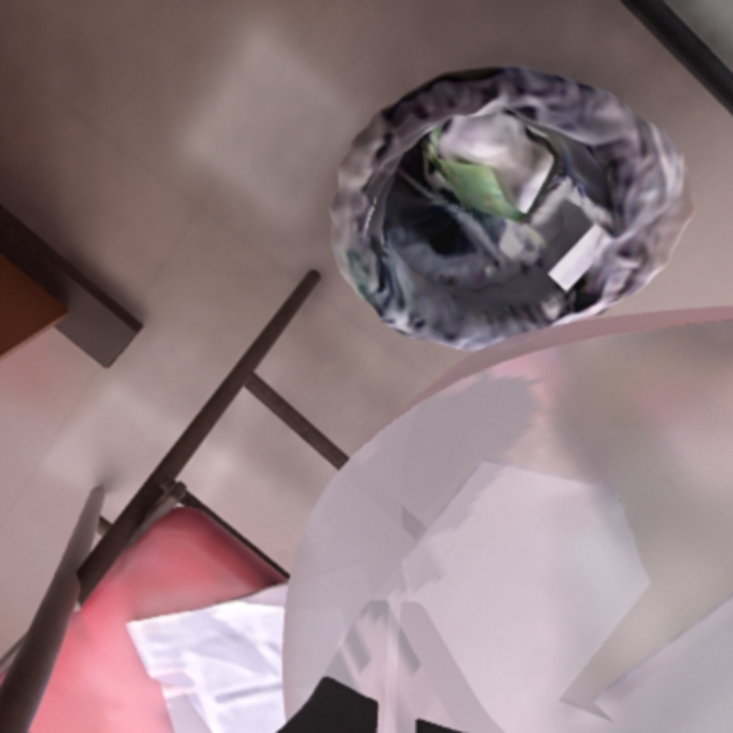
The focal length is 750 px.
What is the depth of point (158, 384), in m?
1.005
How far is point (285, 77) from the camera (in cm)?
83.5
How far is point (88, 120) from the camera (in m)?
0.868
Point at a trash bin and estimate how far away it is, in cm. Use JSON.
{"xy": [509, 178], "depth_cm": 67.4}
